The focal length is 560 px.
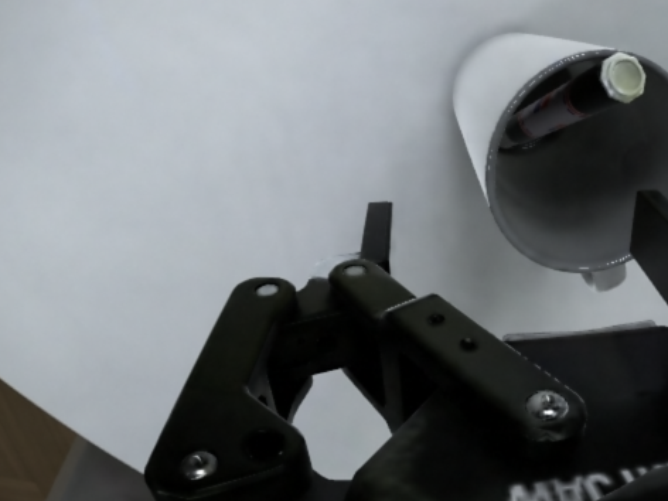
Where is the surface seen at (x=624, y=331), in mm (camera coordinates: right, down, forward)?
(53, 16, 93)

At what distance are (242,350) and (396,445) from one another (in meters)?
0.03

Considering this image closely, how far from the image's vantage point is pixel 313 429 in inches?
16.24

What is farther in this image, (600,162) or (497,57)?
(600,162)

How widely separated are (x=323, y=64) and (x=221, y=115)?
6.4 centimetres

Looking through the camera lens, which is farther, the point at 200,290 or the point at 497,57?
the point at 200,290

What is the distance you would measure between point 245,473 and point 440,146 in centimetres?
26.1

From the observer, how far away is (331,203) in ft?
1.08

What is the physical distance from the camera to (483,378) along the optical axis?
7.9cm

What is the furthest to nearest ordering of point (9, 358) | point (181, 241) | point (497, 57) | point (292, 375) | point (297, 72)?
1. point (9, 358)
2. point (181, 241)
3. point (297, 72)
4. point (497, 57)
5. point (292, 375)

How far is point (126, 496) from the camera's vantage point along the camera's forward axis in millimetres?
1112

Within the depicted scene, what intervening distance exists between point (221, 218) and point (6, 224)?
16.1 centimetres

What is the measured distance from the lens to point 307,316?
11.8 centimetres

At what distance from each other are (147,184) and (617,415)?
30.4cm

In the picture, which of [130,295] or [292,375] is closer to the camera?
[292,375]

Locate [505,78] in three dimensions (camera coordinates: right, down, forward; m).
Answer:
(0.062, -0.062, 0.190)

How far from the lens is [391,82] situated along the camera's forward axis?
0.964 ft

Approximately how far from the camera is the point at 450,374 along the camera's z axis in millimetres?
83

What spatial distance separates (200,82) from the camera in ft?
0.98

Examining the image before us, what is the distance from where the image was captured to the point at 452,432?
3.12 inches

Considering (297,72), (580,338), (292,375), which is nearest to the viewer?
(580,338)

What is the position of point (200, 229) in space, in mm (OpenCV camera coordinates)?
(-82, -12, 340)

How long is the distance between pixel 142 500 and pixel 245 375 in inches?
48.88
